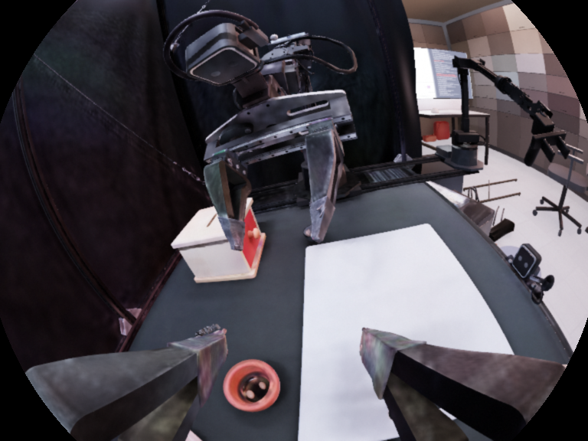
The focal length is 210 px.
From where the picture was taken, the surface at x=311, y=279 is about 35.4 cm away.
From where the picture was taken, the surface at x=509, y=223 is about 107.0 cm away.
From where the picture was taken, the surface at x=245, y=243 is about 41.1 cm away.
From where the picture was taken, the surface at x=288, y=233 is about 51.3 cm away.
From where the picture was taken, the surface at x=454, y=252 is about 31.4 cm away.
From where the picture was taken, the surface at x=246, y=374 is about 21.7 cm away.
